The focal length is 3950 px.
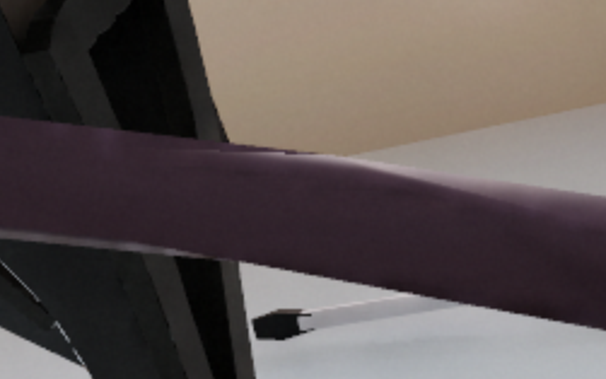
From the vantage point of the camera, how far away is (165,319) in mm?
366

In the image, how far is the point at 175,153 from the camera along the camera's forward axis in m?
0.17

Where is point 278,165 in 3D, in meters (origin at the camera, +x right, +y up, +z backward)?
(-0.001, 0.001, -0.171)

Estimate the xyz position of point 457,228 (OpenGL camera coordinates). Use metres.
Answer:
(0.007, -0.002, -0.167)

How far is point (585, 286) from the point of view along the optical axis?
6.51 inches

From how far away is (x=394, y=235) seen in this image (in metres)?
0.17

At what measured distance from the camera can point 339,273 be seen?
169mm

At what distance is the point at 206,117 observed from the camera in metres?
0.40

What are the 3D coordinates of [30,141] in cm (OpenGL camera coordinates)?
(-1.2, 0.2, -17.3)

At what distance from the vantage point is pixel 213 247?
0.17 meters

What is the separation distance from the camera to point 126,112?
396 mm

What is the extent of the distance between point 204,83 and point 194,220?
0.23 metres

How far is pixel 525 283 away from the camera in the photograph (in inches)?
6.55

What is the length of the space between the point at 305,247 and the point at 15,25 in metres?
0.18
